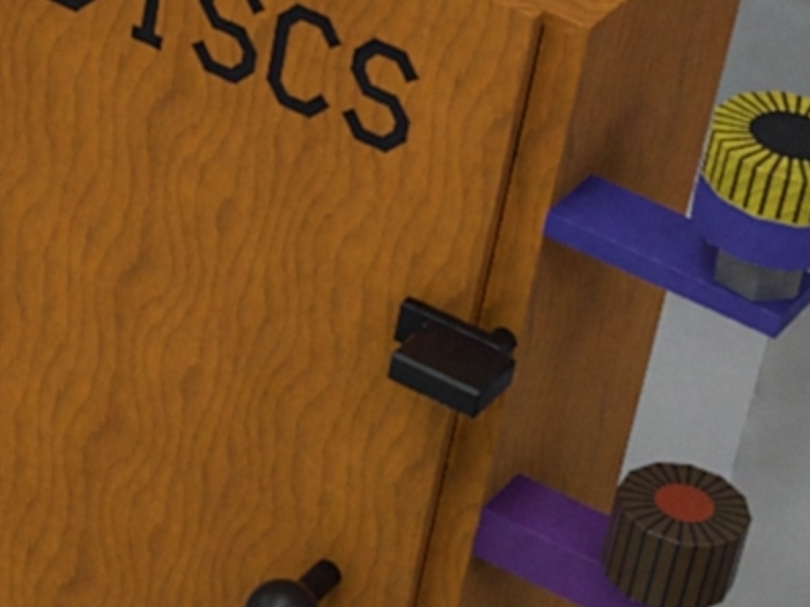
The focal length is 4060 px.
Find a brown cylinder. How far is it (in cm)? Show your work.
Position in the image: (696, 526)
Edges: (610, 519), (742, 555)
Span in the image = √((742 - 610)² + (555 - 519)²) = 137 px
Real span ≈ 4.1 cm
Distance = focal length × real span / span in the image = 4060 × 4.1 / 137 = 121.5 cm
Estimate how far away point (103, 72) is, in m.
1.218
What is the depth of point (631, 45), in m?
1.173
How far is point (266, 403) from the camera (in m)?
1.246
